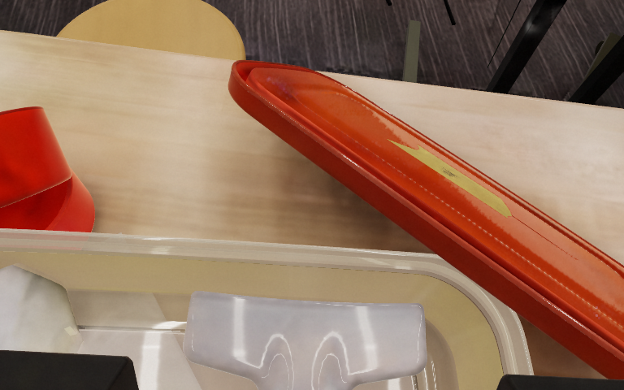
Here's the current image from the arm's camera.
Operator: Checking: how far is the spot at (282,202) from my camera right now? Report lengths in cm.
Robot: approximately 25.4 cm
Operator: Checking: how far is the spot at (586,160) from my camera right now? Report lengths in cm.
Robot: approximately 27.7 cm
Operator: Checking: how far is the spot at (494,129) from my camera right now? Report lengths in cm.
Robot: approximately 28.4 cm
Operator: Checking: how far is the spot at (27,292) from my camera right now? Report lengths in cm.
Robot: approximately 18.8 cm
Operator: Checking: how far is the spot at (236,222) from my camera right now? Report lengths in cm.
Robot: approximately 24.7 cm
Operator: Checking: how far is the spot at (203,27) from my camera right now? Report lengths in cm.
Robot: approximately 73.5 cm
